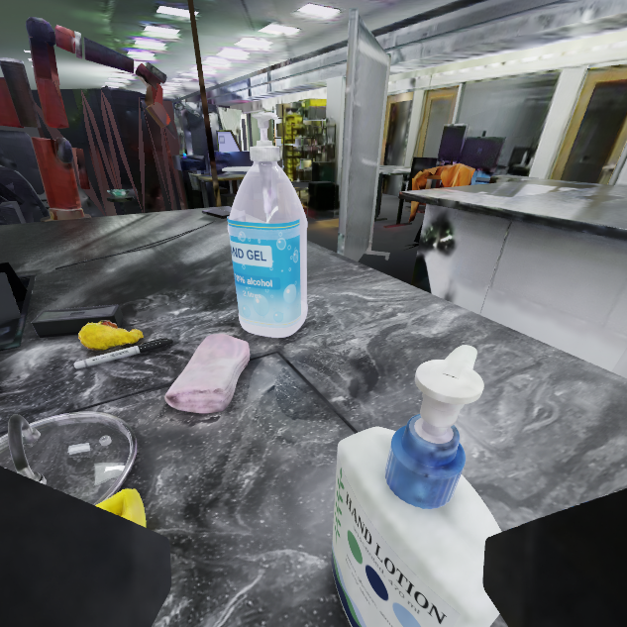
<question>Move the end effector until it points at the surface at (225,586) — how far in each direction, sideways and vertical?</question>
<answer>Left by 66 millimeters, then down by 143 millimeters.</answer>
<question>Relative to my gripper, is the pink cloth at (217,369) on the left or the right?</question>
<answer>Left.</answer>
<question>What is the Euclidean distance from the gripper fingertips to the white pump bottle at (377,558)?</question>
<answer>Roughly 101 millimeters.</answer>
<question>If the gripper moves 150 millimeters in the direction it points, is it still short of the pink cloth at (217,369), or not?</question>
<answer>Yes.</answer>
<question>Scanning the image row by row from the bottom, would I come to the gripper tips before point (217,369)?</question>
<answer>Yes.</answer>
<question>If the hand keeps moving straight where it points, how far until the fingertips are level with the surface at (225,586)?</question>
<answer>Roughly 163 millimeters.</answer>
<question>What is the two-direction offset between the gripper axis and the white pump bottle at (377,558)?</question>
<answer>Right by 28 millimeters, then down by 58 millimeters.</answer>
